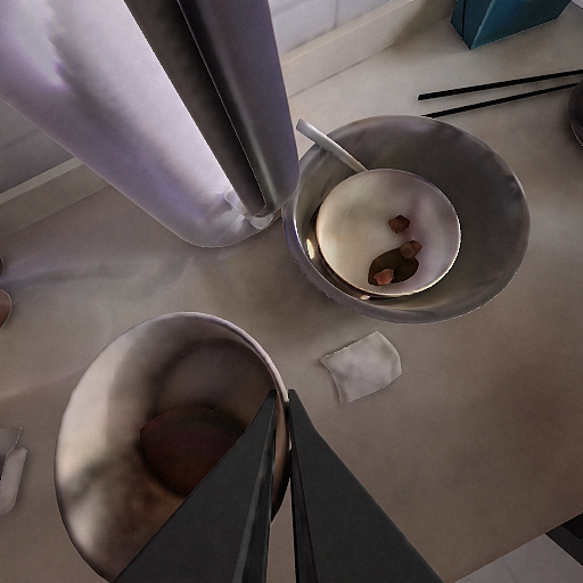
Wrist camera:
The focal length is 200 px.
**Question:** 53 cm: is the black chopstick at [492, 84] farther than that from the camera?
**Answer:** Nope

**Question:** Based on this photo, what's the distance between the white tissue scrap at [378, 360] and the surface at [252, 199] (cm)? Just the number.
**Answer:** 19.8

**Question:** How far from the camera would you say the steel spoon at [349, 158] is (cm)? Just the number.
**Answer:** 20.7

**Question:** What depth does the camera see the surface at [486, 208] at (cm)? Just the number.
**Answer:** 19.3

**Question:** Now find how far the steel spoon at [349, 158] is from the white bowl at [362, 227]. Measure in cm. Just the number.
**Answer:** 7.2

**Question:** distance from the surface at [79, 51] to the black chopstick at [492, 84] (cm)? Just the number.
**Answer:** 44.9

